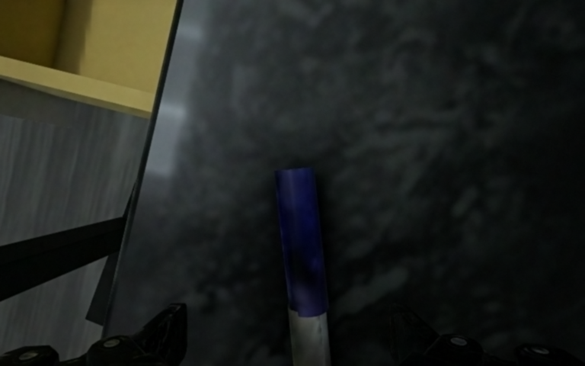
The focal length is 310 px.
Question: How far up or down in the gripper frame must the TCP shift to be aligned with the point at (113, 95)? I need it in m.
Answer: The gripper should go 0.128 metres up.

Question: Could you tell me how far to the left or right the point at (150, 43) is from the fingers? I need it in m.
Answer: Roughly 0.136 metres left for the point at (150, 43).

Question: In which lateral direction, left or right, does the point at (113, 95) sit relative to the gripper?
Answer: The answer is left.

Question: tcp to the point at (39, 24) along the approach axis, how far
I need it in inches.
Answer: 4.8 inches or so.

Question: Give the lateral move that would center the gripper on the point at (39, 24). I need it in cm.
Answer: Approximately 22.7 centimetres left.

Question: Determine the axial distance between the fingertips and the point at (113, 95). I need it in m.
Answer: 0.067 metres from the fingertips.

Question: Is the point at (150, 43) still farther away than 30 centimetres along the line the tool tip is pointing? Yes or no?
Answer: no

